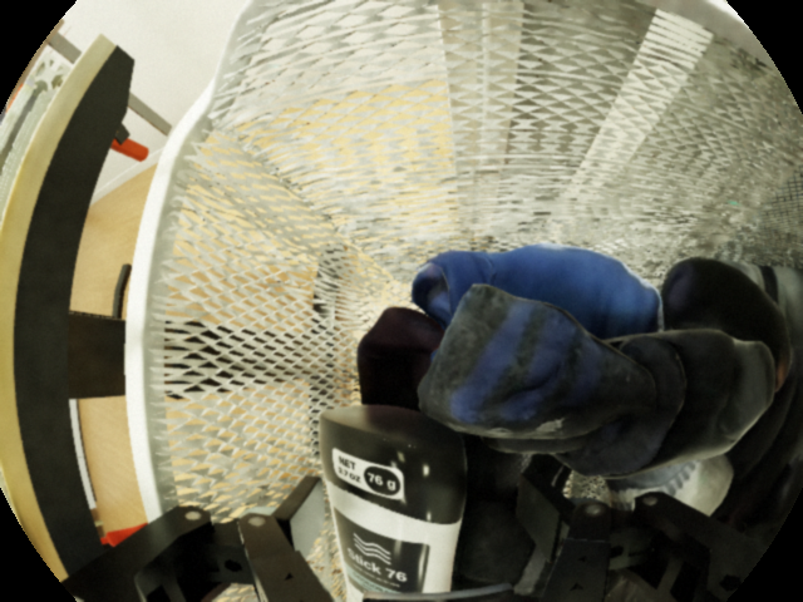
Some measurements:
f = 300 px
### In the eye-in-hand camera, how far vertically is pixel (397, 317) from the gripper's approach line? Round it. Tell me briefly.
Jog 8 centimeters up.

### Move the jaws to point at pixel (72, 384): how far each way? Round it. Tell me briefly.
Adjust 31 centimeters to the left and 1 centimeter up.

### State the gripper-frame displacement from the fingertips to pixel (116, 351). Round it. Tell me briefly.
Go 30 centimeters to the left, 4 centimeters up and 9 centimeters forward.

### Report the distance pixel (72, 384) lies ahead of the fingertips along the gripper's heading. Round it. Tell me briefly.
Estimated 4 centimeters.

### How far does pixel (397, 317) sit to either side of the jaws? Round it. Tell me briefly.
1 centimeter to the left, roughly.

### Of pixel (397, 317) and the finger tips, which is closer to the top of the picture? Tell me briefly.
Pixel (397, 317) is nearer the top of the picture than the finger tips.

